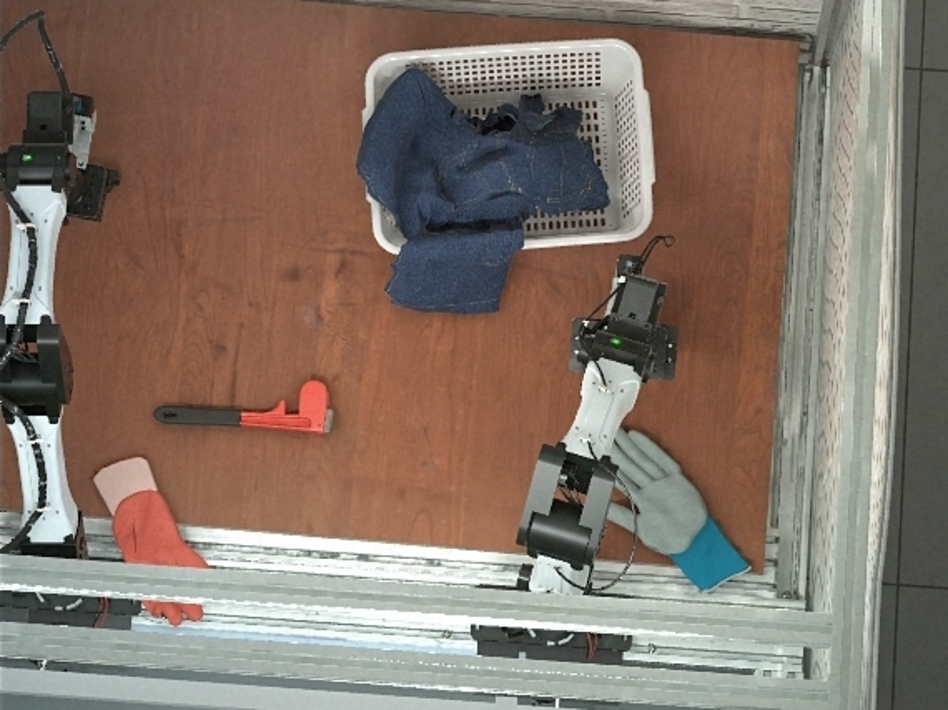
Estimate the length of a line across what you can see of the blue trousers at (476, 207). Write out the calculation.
Actual size ≈ 26.8 cm
Edge pixels: (454, 312), (499, 106)
Size in pixels = √((499 − 454)² + (312 − 106)²) = 211 px
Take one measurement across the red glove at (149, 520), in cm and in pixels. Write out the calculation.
Actual size ≈ 7.7 cm
Edge pixels: (115, 540), (169, 509)
Size in pixels = √((169 − 115)² + (540 − 509)²) = 62 px
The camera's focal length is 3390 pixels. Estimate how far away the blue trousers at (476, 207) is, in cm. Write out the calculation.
Distance from the camera = focal length × actual size ÷ size in pixels = 3390 × 26.8 ÷ 211 = 430.6 cm
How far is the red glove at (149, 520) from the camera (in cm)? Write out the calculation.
Distance from the camera = focal length × actual size ÷ size in pixels = 3390 × 7.7 ÷ 62 = 421.0 cm
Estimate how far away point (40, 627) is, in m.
3.20
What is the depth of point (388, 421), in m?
4.27
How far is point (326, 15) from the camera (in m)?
4.42
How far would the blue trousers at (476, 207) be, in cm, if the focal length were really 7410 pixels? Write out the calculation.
Distance from the camera = focal length × actual size ÷ size in pixels = 7410 × 26.8 ÷ 211 = 941.2 cm
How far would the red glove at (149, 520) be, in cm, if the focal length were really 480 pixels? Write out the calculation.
Distance from the camera = focal length × actual size ÷ size in pixels = 480 × 7.7 ÷ 62 = 59.6 cm
